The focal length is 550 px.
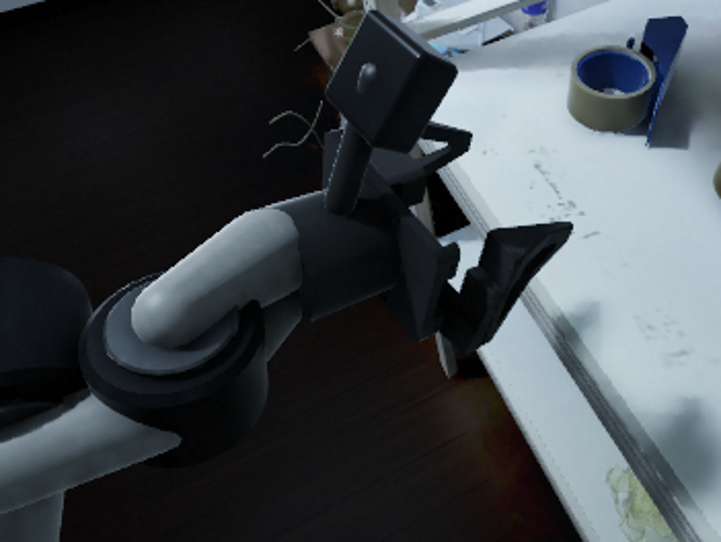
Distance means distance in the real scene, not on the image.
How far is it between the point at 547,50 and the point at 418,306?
0.505 meters

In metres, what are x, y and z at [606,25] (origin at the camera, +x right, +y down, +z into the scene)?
(0.312, -0.313, 0.631)

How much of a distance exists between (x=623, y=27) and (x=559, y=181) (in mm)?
275

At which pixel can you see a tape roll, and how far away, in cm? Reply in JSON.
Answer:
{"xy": [588, 109], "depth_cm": 52.3}

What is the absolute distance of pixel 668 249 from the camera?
456 mm

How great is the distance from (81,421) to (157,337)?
0.034 meters

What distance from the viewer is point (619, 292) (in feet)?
1.463

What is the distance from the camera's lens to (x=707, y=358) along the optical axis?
401 mm

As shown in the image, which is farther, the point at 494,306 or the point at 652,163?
the point at 652,163

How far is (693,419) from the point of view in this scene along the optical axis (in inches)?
15.07

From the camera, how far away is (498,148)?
558 millimetres

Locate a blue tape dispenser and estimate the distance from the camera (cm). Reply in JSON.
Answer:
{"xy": [664, 42], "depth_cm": 51.0}

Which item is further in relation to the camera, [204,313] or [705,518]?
[705,518]

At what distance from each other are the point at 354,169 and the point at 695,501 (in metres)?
0.329

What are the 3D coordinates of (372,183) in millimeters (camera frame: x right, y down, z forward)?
(7, -42, 260)

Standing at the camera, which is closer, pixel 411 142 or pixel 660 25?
pixel 411 142

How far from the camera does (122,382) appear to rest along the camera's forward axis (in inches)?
7.78

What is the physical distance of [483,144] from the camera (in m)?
0.565

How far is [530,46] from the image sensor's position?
2.086ft
